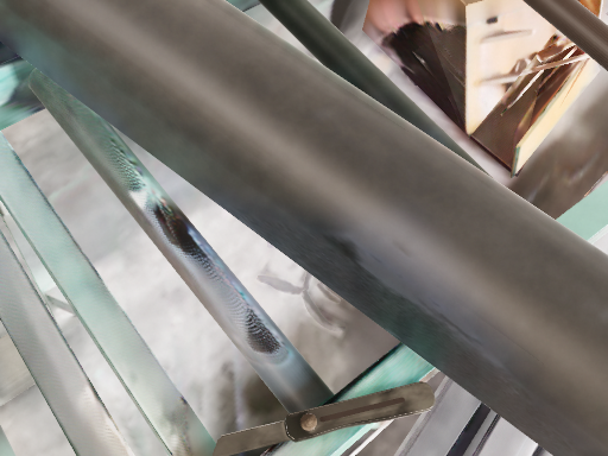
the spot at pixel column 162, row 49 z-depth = 0.645 m.
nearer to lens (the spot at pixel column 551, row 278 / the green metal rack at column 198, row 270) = The spot at pixel column 551, row 278.
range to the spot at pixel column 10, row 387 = 1.280 m.
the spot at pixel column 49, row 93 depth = 0.810 m.
